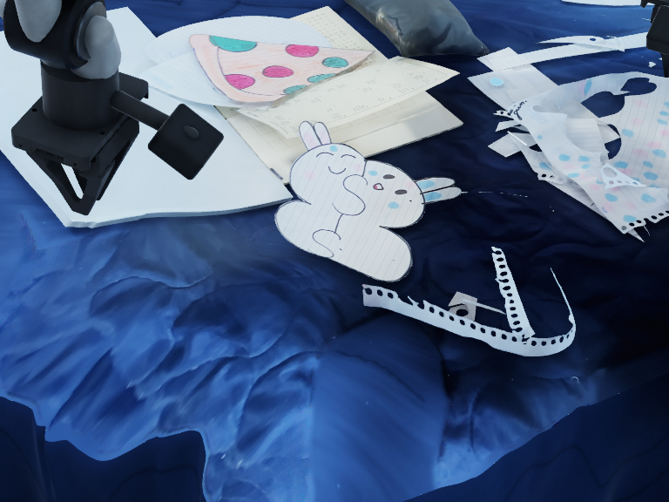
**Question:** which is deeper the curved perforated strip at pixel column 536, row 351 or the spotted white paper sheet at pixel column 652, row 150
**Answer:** The spotted white paper sheet.

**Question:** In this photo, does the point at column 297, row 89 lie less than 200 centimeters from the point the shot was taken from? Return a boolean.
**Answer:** True

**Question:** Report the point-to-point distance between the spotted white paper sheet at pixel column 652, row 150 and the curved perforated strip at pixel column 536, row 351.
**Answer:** 32.7 centimeters.

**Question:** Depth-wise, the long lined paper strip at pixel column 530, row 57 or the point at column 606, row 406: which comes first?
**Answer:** The point at column 606, row 406.

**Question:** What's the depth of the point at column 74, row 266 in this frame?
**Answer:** 114.8 centimeters.

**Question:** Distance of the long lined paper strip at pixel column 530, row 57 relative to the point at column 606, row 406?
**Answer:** 48.7 centimeters.

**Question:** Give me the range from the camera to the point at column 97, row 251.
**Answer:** 115.1 centimeters.

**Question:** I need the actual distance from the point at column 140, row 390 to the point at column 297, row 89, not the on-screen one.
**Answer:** 39.1 centimeters.

